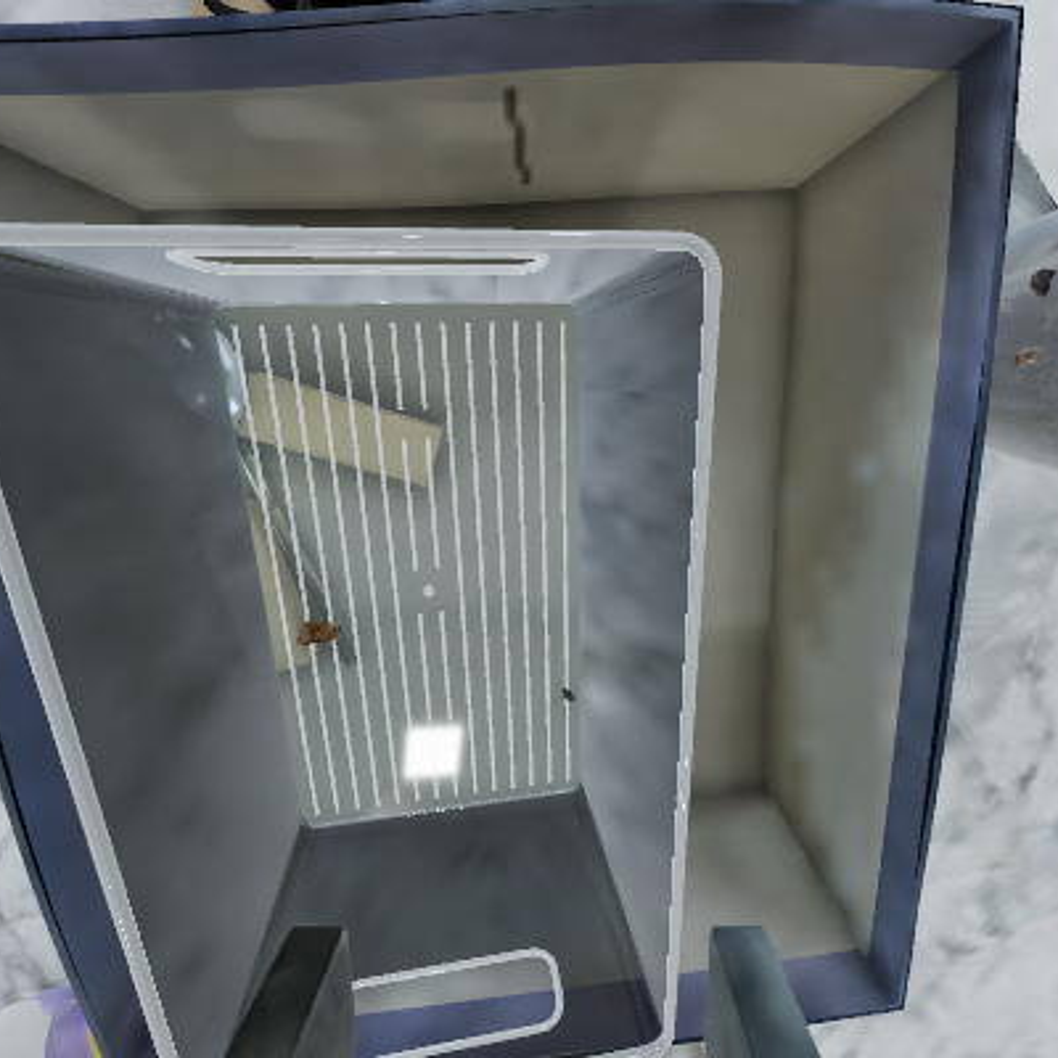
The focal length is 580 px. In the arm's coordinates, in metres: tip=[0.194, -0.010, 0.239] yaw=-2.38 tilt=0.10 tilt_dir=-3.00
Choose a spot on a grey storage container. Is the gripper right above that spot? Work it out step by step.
Grey storage container: pixel (532, 503)
Spot straight below the gripper: (509, 566)
Offset right in the picture ≈ 0.011 m
Offset up in the picture ≈ 0.029 m
Picture right, in the arm's axes = (cos(yaw), sin(yaw)) = (cos(-2.38), sin(-2.38)) = (-0.724, -0.690)
Picture up, in the arm's axes = (-sin(yaw), cos(yaw)) = (0.690, -0.724)
Move = offset right × picture right + offset up × picture up = 0.011 × (-0.724, -0.690) + 0.029 × (0.690, -0.724) = (0.012, -0.029) m
New position = tip + move = (0.194, -0.010) + (0.012, -0.029) = (0.206, -0.039) m
Length of the move = √(0.012² + (-0.029)²) = 0.031 m
Lined up (within 0.02 m)? 0.031 ≥ 0.02, so no
